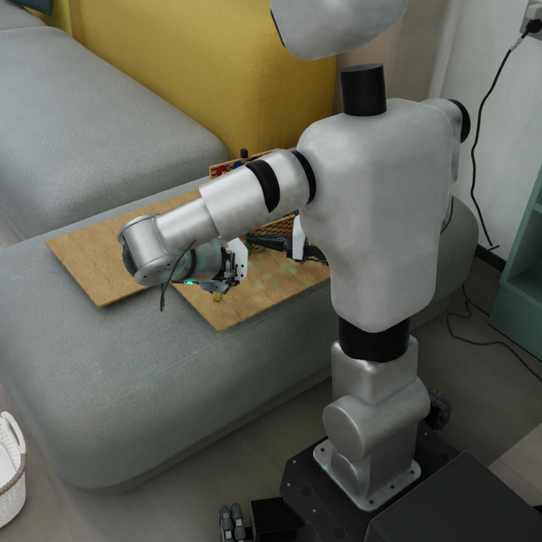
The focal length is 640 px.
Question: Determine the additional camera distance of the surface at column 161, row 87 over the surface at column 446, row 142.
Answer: 116cm

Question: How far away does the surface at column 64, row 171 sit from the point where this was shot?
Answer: 166cm

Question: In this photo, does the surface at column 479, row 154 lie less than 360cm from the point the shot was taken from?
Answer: yep

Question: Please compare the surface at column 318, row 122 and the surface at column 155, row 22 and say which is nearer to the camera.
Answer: the surface at column 318, row 122

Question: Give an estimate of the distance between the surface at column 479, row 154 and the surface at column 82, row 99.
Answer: 121cm

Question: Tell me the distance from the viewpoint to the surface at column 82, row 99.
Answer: 197cm

